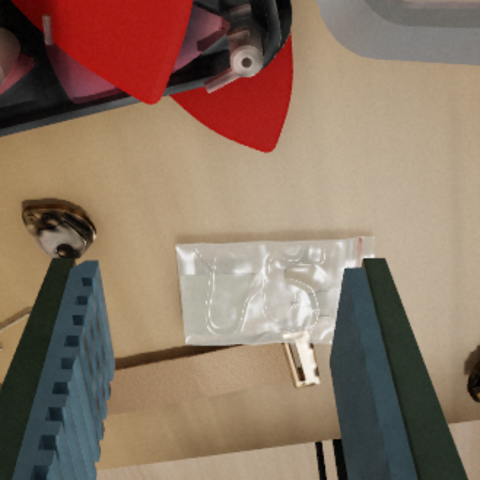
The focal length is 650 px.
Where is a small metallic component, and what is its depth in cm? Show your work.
Location: (56, 238)
Edge pixels: (29, 231), (95, 231)
Apparent size = 95 - 29 = 66 px
Physical size ≈ 2.0 cm
Distance = focal length * physical size / apparent size = 650 * 2.0 / 66 = 19.7 cm
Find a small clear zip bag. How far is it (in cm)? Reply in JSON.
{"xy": [231, 304], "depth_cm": 20.4}
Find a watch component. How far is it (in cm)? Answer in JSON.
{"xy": [312, 380], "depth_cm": 23.2}
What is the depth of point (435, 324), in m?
0.219
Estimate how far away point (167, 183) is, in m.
0.183
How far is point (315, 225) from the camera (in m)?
0.192
